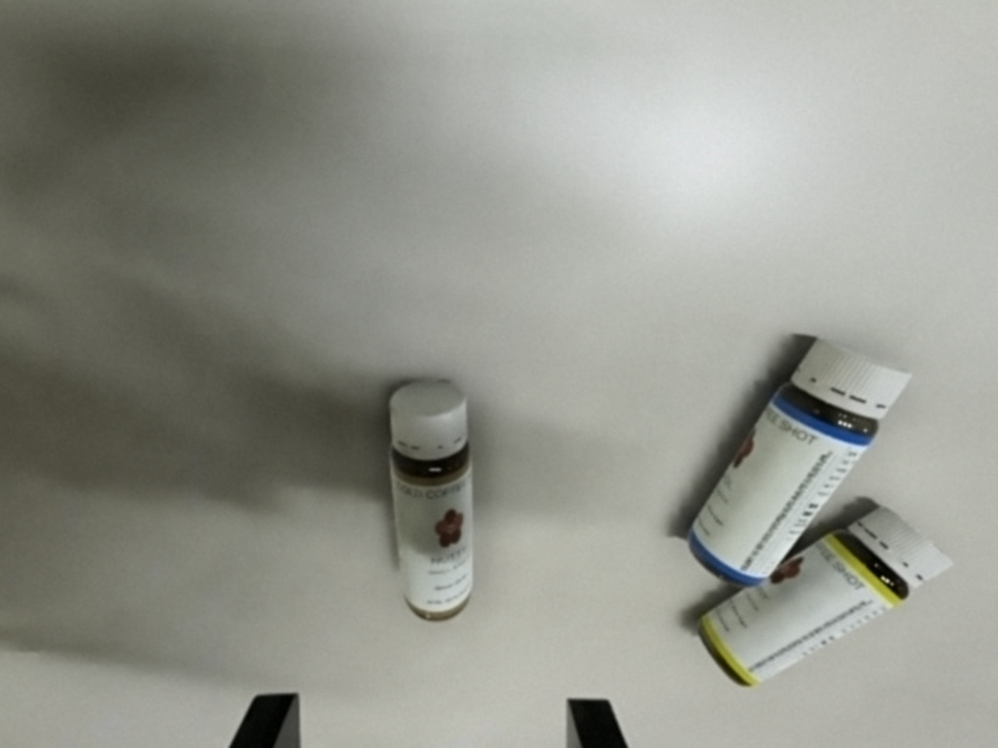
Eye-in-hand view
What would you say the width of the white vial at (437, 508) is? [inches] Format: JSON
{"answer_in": 0.9}
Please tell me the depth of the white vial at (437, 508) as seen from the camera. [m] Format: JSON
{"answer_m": 0.129}
